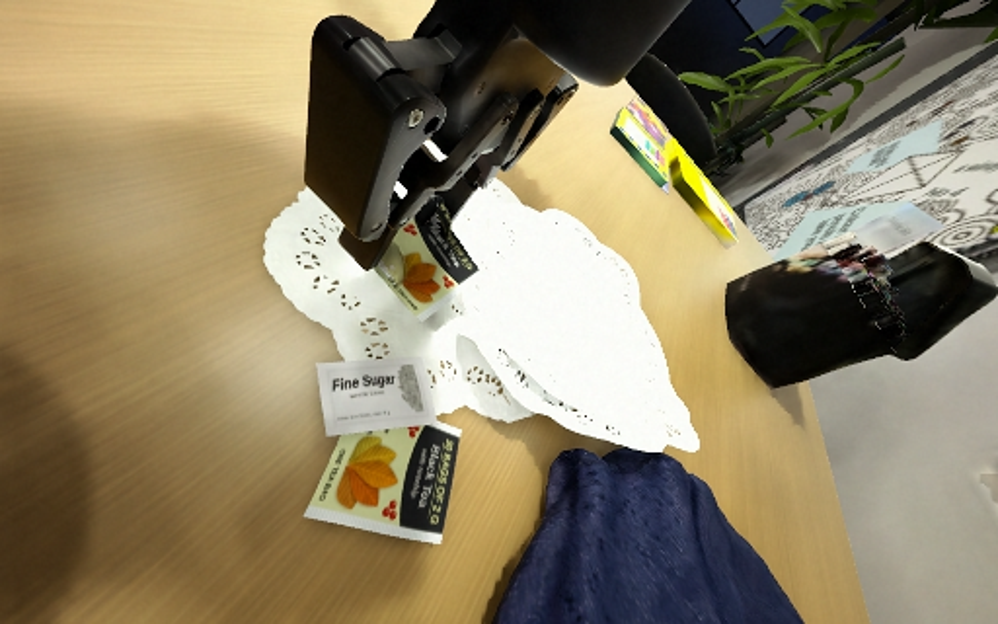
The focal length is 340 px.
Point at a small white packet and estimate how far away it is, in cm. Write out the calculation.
Position in the image: (379, 408)
Opposite edges: (321, 400), (428, 387)
Apparent size = √((428 − 321)² + (400 − 387)²) = 108 px
Actual size ≈ 5.5 cm
Depth = focal length × actual size / apparent size = 340 × 5.5 / 108 = 17.3 cm
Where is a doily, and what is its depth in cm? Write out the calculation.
Position in the image: (607, 389)
Opposite edges: (484, 232), (689, 422)
Apparent size = √((689 − 484)² + (422 − 232)²) = 280 px
Actual size ≈ 23.6 cm
Depth = focal length × actual size / apparent size = 340 × 23.6 / 280 = 28.7 cm
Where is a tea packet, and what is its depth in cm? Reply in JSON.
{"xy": [422, 262], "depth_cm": 19.4}
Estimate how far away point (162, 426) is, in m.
0.133
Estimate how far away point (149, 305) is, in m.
0.147
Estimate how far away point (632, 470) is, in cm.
22.2
